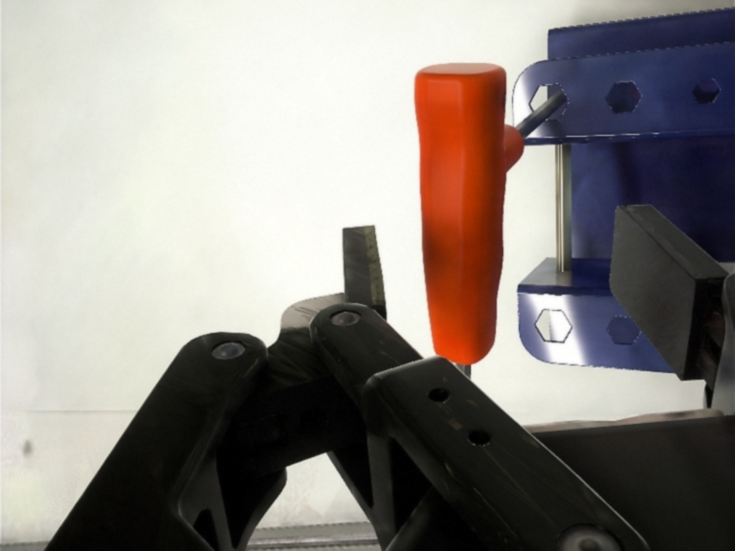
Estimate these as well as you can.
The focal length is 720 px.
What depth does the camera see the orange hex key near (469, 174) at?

0.157 m

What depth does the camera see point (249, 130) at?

0.358 m

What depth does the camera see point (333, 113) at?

0.335 m

